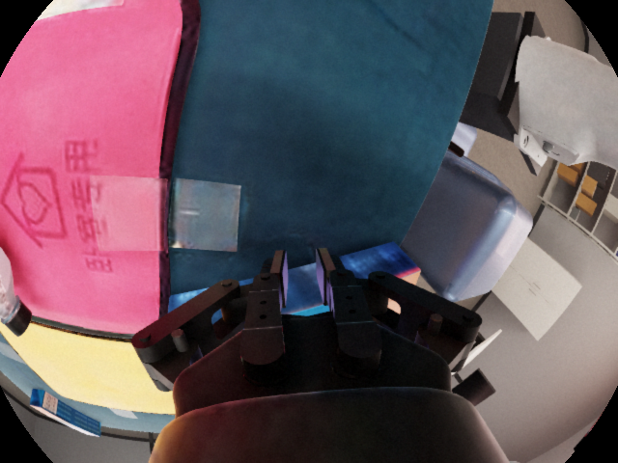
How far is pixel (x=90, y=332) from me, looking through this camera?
About 15 cm.

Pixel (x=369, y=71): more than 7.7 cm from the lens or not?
yes

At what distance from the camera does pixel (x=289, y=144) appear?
That's 14 cm.

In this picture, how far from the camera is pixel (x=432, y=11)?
Depth: 11 cm.

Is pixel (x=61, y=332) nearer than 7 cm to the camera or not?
no

